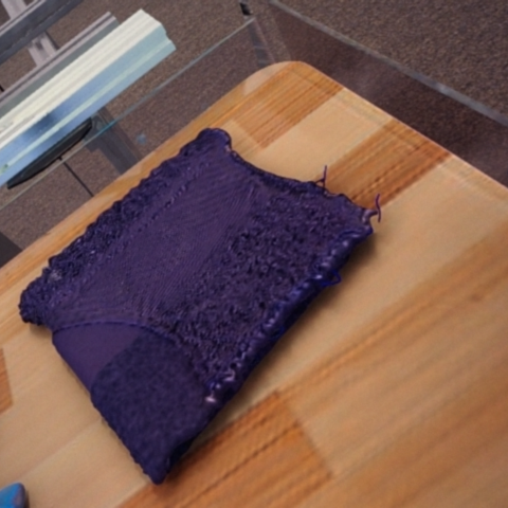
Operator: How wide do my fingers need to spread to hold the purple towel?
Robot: 96 mm
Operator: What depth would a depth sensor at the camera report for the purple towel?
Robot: 181 mm
